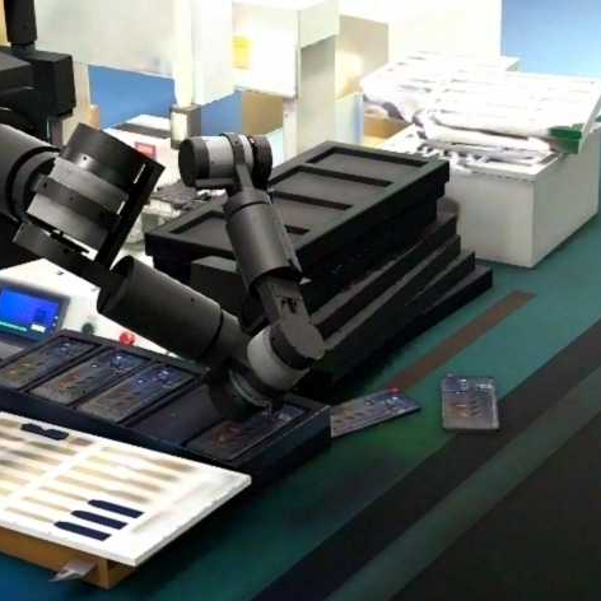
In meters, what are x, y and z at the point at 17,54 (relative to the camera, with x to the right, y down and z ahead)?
(-0.433, -0.377, 2.745)

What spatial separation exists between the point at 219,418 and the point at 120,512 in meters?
0.257

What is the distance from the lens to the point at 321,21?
278.0cm

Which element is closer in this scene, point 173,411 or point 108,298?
point 108,298

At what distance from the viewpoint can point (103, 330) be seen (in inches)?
106.02

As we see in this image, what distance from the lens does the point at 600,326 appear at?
270.0cm

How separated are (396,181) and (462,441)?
0.437 metres

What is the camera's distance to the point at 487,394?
2.480 m

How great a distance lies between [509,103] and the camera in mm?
3046

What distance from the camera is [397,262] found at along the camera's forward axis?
8.532 ft

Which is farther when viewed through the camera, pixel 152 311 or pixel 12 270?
pixel 12 270

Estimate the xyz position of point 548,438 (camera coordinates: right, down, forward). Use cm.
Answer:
(31.4, 17.5, 230.2)

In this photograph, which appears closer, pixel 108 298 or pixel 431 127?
pixel 108 298

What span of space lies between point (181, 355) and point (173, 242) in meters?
0.428

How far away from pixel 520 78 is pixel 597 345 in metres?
0.726

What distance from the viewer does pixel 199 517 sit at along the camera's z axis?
2098 mm

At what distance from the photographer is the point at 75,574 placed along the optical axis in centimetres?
202.2
